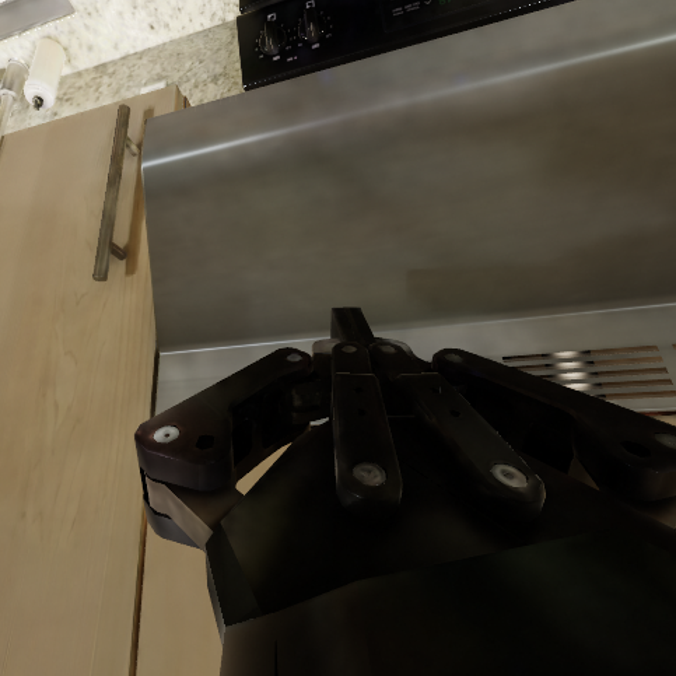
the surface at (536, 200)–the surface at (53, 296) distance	39.3 centimeters.
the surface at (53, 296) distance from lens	31.9 centimeters.
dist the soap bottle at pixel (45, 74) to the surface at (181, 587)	108.9 centimeters.
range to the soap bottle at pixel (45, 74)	70.7 centimeters.
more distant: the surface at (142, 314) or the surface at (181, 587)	The surface at (142, 314).
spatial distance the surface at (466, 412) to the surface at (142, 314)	29.6 centimeters.
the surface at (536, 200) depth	21.1 centimeters.
